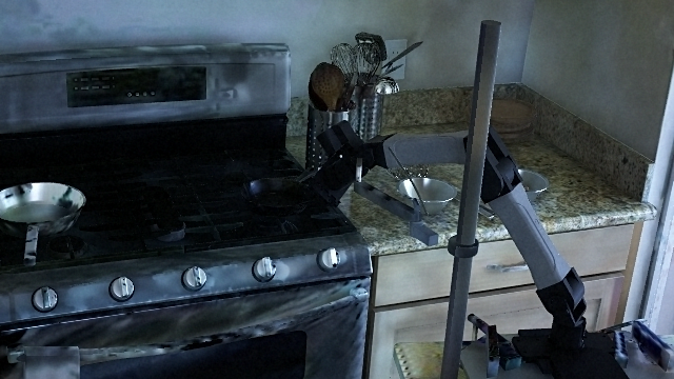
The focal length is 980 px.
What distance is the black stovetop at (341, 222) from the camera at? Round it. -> 2.1 m
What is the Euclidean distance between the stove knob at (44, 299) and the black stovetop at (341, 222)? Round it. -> 0.7 m
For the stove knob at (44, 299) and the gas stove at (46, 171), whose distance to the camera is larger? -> the gas stove
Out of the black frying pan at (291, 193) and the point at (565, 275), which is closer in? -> the point at (565, 275)
